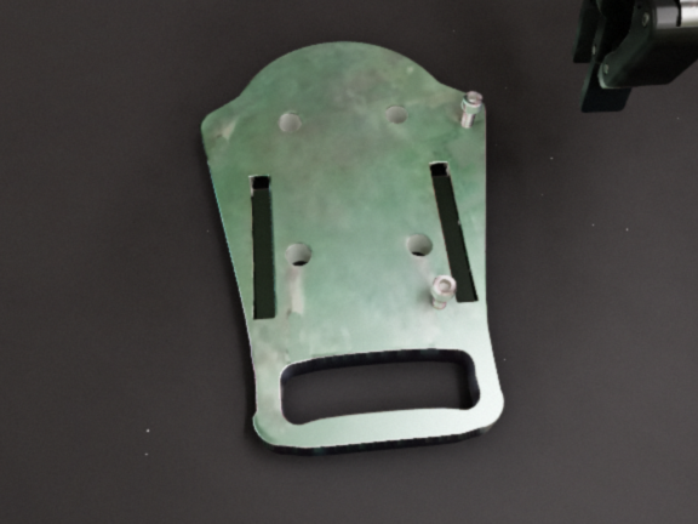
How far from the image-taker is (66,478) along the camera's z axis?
0.322m

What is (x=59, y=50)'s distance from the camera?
471 millimetres

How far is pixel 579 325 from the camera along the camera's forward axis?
1.206 ft

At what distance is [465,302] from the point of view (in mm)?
351

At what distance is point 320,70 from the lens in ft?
1.426

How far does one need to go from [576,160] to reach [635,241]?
0.068 meters

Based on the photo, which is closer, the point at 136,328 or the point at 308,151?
the point at 136,328

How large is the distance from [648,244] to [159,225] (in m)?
0.306

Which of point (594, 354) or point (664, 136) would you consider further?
point (664, 136)

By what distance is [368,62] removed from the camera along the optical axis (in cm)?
43.9

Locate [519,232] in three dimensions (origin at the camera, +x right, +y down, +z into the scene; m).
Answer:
(0.107, -0.019, 0.398)

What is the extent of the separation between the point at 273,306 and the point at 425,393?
0.097 meters

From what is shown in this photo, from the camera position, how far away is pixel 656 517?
318mm

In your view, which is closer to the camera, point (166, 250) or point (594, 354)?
point (594, 354)

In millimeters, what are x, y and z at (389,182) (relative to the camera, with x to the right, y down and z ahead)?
(25, -49, 390)

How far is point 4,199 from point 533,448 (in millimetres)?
356

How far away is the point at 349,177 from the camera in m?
0.391
